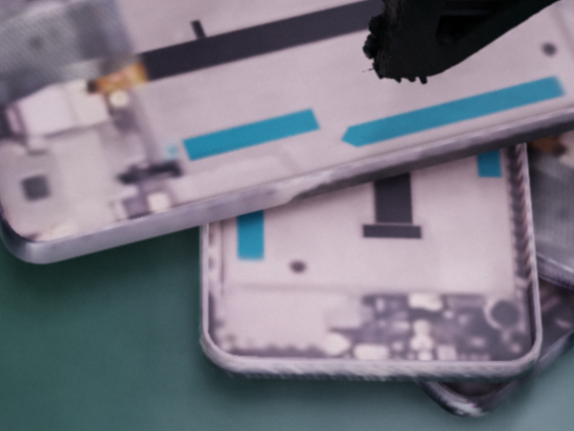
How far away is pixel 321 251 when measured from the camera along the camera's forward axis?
57.3cm

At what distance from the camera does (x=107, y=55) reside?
59.1 cm

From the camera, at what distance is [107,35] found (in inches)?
23.39

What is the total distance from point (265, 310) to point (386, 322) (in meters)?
0.027

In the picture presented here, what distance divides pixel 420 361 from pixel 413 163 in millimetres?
50

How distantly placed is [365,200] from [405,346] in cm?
4.0

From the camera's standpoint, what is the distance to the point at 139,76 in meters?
0.588

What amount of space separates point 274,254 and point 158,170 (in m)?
0.033

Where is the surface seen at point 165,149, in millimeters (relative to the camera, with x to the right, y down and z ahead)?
(-28, -15, 577)

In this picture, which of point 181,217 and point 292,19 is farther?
point 292,19

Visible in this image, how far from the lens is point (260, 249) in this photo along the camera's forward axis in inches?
22.55

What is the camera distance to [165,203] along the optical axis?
56.8 centimetres

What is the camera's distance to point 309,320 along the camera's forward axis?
56.3 centimetres

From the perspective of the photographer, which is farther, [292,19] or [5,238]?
[292,19]

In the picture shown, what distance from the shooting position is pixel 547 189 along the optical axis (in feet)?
1.960

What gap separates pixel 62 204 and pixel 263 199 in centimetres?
4.5

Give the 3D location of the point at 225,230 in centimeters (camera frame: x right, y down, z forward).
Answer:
(-1.4, 0.3, 57.5)

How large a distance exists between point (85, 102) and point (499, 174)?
9.8 centimetres

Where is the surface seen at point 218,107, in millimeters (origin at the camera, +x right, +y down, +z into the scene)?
(-16, -25, 584)

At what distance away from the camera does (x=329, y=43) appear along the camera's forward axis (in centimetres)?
59.7
